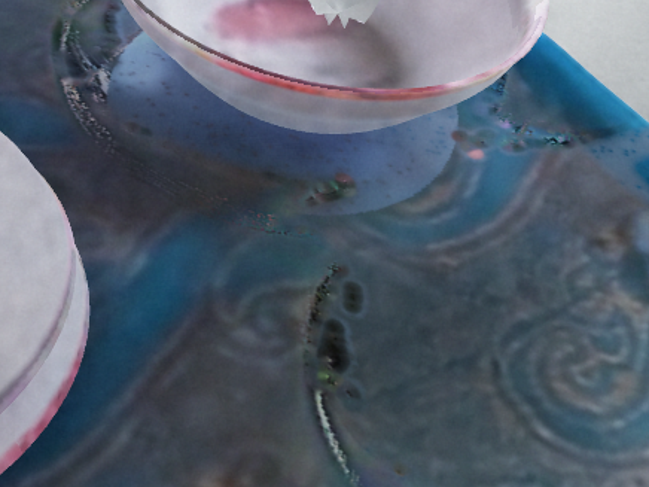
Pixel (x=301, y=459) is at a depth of 301 millimeters.
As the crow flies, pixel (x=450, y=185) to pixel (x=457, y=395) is 95 millimeters.
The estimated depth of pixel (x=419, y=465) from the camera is 306 millimeters.
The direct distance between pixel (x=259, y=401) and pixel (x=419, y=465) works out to 49 millimeters.
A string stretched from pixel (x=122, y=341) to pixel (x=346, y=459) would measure 74 millimeters.
